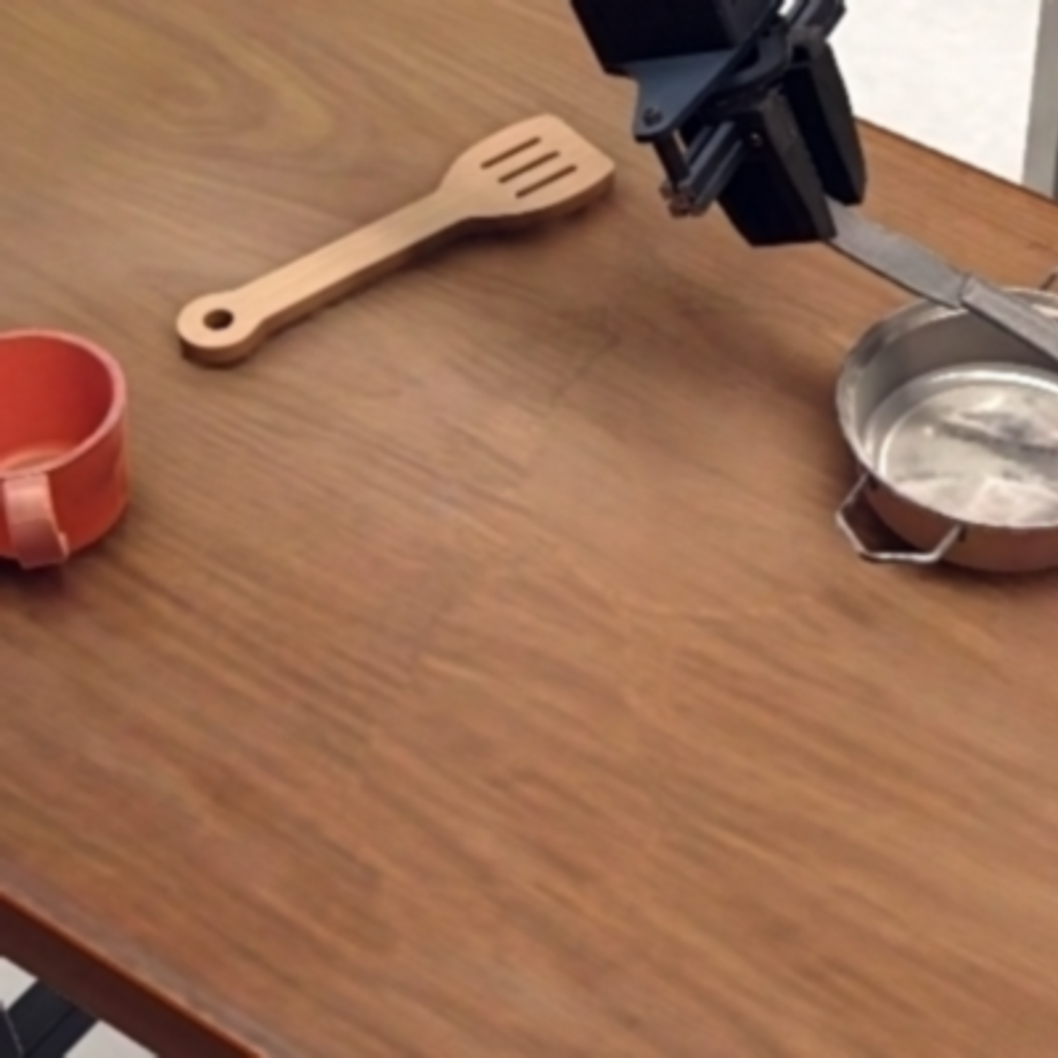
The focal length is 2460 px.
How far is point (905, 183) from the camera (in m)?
0.827
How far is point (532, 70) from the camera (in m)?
0.863
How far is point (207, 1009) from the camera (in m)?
0.603
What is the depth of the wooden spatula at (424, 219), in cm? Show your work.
Physical size ~ 15.2 cm
Opposite edges: (177, 328), (594, 145)
Size in pixels = sqrt((594 - 177)**2 + (328 - 145)**2) = 455 px
Distance = focal length * physical size / size in pixels = 2460 * 15.2 / 455 = 82.2 cm
